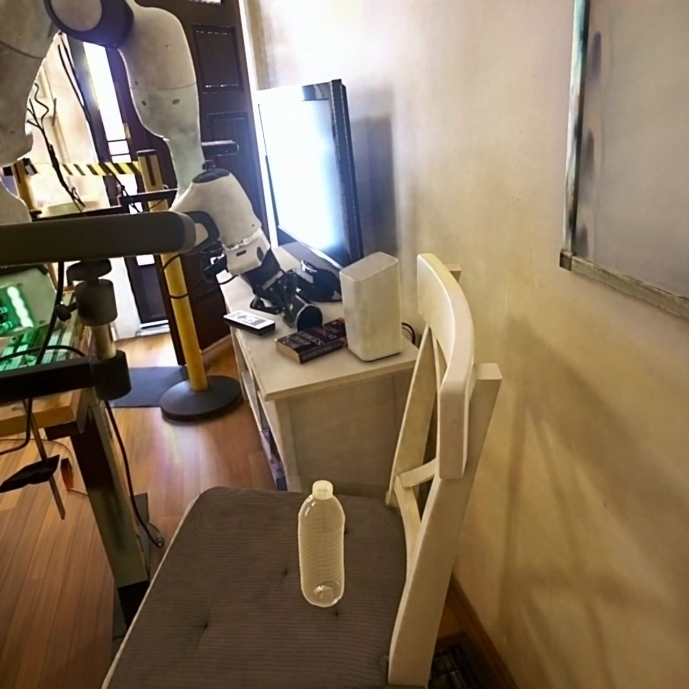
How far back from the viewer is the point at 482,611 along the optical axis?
1.249 m

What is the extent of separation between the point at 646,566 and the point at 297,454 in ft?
2.309

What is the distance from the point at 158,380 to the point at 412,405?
78.72 inches

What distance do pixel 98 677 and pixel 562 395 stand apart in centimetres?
120.9

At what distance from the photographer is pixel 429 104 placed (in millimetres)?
1036

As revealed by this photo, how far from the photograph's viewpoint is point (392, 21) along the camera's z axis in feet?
3.711

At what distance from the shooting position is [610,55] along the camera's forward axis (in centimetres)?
58.0

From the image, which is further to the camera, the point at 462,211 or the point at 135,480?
the point at 135,480

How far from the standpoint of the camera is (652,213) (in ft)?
1.862

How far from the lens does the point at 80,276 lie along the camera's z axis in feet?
1.376

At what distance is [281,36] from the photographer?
221.4 centimetres

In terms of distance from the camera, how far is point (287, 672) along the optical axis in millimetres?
717

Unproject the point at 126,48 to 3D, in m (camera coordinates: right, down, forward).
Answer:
(-0.342, -0.465, 0.870)

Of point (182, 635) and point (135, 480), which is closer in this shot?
point (182, 635)

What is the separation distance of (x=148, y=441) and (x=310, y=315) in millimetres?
1159

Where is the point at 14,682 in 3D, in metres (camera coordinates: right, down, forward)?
(-0.759, 0.776, 1.271)

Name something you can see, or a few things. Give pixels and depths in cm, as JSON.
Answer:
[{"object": "yellow post", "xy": [204, 398], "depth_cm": 233.0}, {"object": "remote control", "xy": [267, 327], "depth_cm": 138.9}, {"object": "flat screen tv", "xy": [331, 202], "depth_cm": 139.9}, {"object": "white chair", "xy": [426, 551], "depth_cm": 60.2}, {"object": "white router box", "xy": [360, 300], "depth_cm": 113.2}, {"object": "paperback book", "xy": [314, 345], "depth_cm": 124.0}]

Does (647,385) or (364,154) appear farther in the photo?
(364,154)
